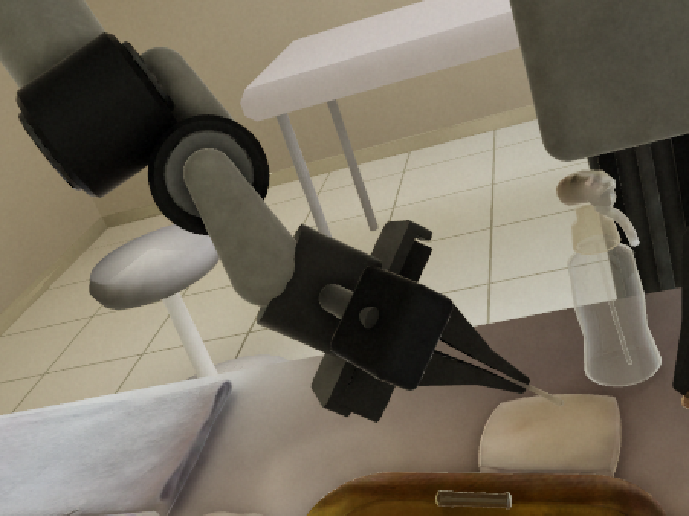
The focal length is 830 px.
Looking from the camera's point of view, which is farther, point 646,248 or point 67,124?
point 646,248

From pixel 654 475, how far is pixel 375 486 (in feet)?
0.545

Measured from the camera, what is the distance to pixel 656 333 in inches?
22.93

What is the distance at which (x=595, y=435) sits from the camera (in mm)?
492

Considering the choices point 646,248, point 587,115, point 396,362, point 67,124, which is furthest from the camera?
point 646,248

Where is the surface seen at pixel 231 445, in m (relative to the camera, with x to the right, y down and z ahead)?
(-0.086, 0.142, 0.628)

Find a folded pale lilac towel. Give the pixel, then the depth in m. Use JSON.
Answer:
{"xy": [28, 474], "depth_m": 0.663}

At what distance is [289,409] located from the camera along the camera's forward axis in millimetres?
647

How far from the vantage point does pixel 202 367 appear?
2.316 metres

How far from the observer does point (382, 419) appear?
0.596 meters

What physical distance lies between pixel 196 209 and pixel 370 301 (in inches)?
4.02

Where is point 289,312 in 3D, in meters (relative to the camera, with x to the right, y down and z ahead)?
(-0.027, 0.027, 0.409)

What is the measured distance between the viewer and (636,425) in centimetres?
50.5

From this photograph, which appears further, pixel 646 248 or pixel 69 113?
pixel 646 248

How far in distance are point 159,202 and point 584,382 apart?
317 mm

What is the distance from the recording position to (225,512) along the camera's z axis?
1.805 feet

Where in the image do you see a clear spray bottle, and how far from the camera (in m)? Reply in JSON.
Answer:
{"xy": [605, 267], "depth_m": 0.507}

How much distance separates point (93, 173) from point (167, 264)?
1698 millimetres

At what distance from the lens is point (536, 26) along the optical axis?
647 millimetres
